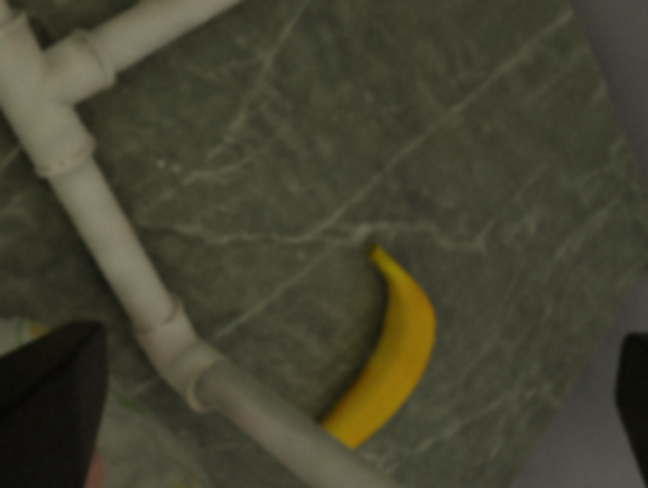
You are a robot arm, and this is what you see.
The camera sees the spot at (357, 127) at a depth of 21.9 inches.
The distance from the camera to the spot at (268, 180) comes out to 20.4 inches.
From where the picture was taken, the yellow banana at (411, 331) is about 23.7 inches away.
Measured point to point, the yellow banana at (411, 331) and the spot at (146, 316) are 8.6 inches apart.
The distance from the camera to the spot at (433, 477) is 28.8 inches.
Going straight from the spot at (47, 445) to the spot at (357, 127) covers 19.0 inches.
